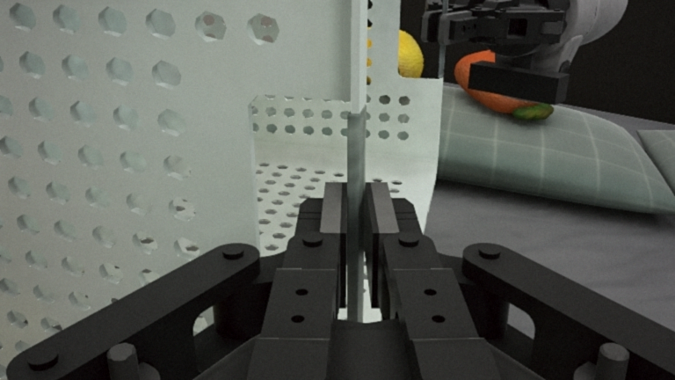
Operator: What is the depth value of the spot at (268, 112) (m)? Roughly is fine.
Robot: 1.16 meters
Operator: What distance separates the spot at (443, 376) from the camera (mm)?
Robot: 99 millimeters
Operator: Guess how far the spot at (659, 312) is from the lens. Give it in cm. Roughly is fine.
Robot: 83 centimeters
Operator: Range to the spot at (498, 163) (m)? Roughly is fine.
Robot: 1.07 meters
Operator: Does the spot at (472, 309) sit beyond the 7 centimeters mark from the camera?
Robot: Yes
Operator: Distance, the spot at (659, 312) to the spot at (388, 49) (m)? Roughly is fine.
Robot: 0.56 meters
